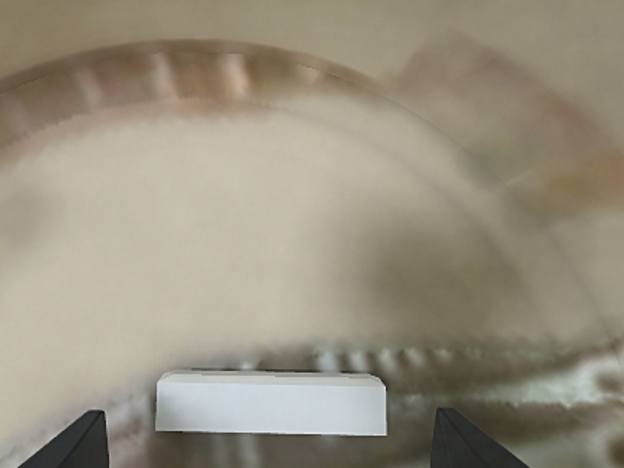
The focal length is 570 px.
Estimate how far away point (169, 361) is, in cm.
13.1
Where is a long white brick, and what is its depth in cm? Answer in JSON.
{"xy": [288, 397], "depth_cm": 12.1}
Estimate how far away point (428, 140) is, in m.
0.130
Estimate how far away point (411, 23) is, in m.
0.105
